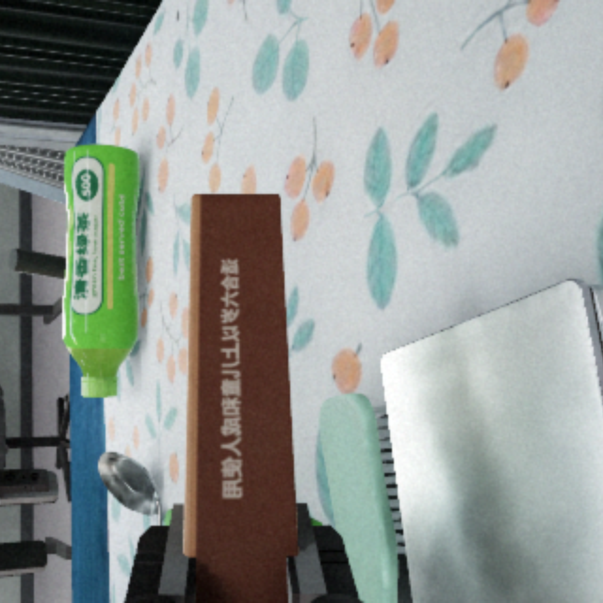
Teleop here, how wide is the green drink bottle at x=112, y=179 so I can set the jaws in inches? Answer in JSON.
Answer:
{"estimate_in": 2.3}
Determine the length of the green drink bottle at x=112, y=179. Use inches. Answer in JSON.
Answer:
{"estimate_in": 7.6}
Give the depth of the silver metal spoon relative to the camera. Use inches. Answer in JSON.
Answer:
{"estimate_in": 24.7}
